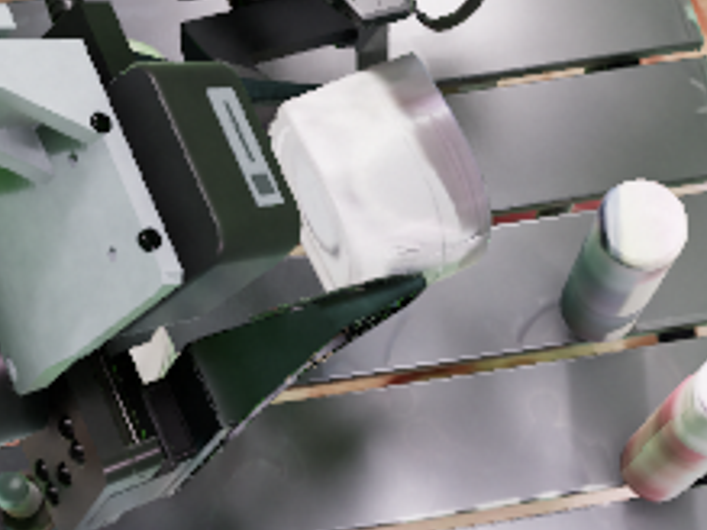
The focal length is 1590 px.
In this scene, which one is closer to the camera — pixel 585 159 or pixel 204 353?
pixel 204 353

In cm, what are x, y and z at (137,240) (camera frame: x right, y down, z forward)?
(-3.9, -0.4, 28.8)

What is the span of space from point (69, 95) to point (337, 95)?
0.384 feet

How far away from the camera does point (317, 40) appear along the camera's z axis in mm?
488

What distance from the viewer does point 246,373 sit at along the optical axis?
0.352 m

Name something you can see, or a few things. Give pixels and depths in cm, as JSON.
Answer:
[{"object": "cylindrical container", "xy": [592, 289], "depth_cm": 62.3}, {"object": "slim cosmetic bottle", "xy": [656, 470], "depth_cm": 61.1}]

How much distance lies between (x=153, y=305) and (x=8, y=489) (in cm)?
33.2

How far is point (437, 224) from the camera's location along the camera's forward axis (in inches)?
15.47

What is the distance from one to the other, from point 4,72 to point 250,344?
0.098 metres

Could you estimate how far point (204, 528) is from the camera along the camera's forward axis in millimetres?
664

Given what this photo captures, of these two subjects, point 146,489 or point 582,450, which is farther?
point 582,450

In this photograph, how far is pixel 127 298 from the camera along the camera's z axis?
29.4cm

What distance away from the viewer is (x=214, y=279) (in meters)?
0.298

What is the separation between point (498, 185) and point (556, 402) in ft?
0.330

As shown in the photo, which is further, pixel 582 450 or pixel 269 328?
pixel 582 450

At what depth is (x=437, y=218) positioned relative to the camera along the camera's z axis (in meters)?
0.392

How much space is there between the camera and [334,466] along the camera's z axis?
26.44 inches

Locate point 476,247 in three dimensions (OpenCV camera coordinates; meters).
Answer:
(0.031, -0.005, 0.405)
